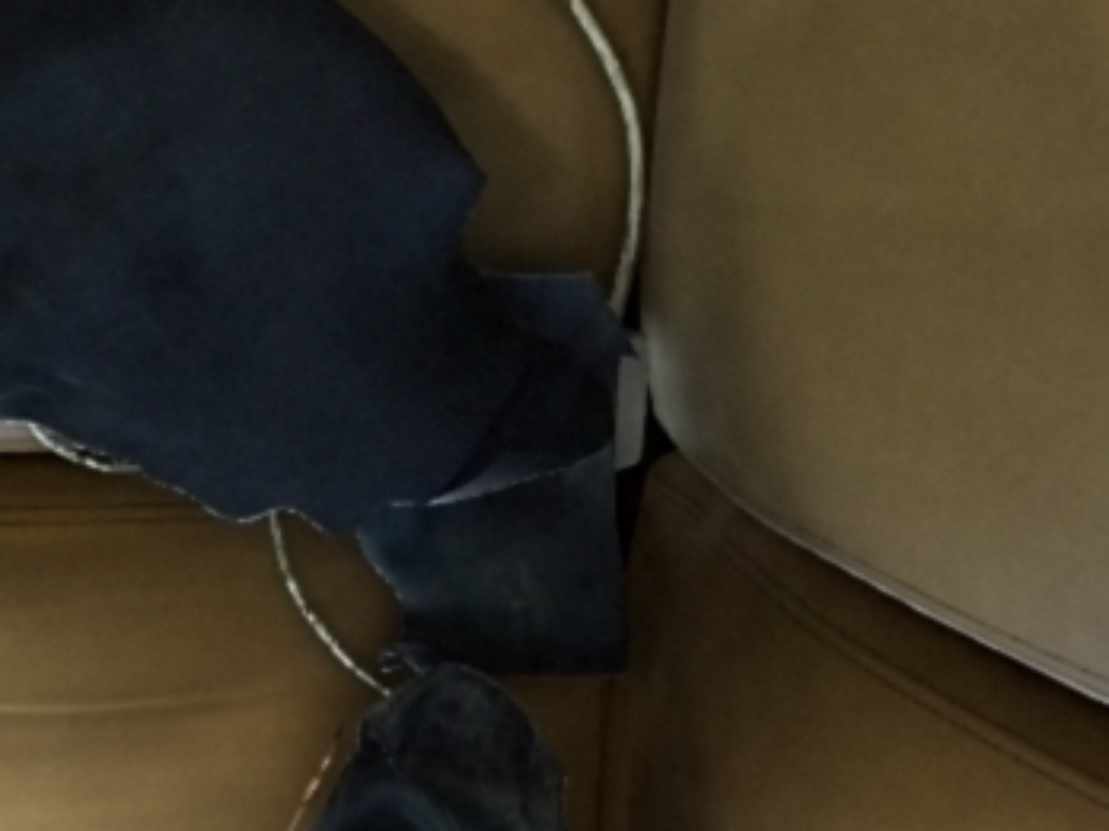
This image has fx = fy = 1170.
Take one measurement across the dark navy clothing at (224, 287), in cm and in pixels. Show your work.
Physical size ≈ 22.5 cm
Opposite edges: (143, 472), (347, 12)
Apparent size = √((347 − 143)² + (472 − 12)²) = 503 px
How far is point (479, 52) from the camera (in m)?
0.54
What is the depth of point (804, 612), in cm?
47.1
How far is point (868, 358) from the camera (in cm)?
39.9
